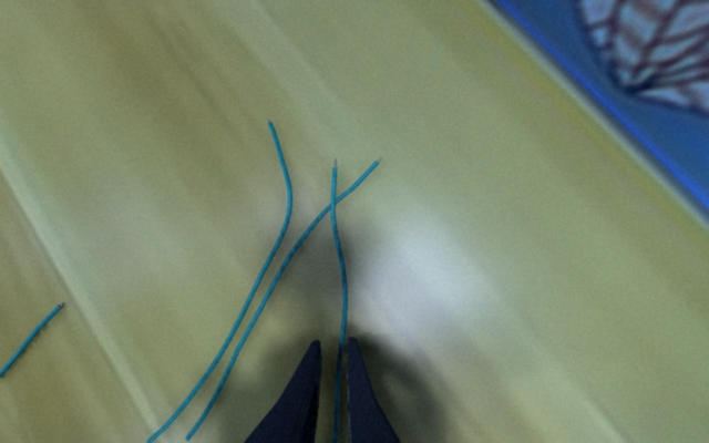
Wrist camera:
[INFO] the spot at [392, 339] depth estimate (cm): 12.6
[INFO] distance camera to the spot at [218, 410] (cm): 12.9
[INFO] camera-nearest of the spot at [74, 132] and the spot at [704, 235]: spot at [704, 235]
